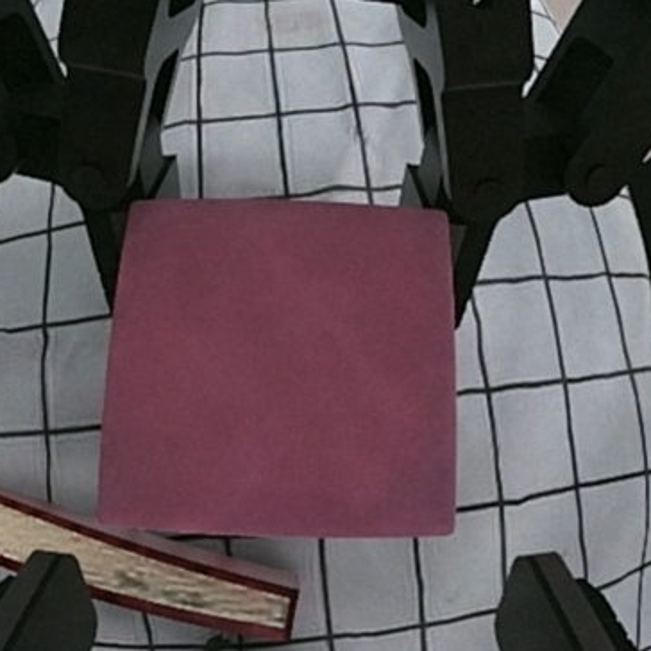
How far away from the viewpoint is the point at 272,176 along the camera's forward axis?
0.221 m

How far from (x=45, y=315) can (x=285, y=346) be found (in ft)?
0.583

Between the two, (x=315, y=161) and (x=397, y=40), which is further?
(x=397, y=40)

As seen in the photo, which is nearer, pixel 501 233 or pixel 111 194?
pixel 111 194

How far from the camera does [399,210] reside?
7.6 centimetres

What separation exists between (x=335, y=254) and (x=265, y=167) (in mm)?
165

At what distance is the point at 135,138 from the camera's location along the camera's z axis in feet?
0.210

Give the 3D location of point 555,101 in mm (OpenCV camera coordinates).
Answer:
(42, -42, 79)

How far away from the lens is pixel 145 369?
66 millimetres

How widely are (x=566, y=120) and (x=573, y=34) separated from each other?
0.018 metres

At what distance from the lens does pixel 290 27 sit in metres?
0.247

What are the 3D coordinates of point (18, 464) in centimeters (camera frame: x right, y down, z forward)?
(-13.3, 5.7, 18.0)

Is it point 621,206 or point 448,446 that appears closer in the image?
point 448,446

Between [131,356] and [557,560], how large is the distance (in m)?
0.074

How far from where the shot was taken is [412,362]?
6.9cm

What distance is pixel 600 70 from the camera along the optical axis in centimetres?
7.4

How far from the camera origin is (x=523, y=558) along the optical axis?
0.234 ft
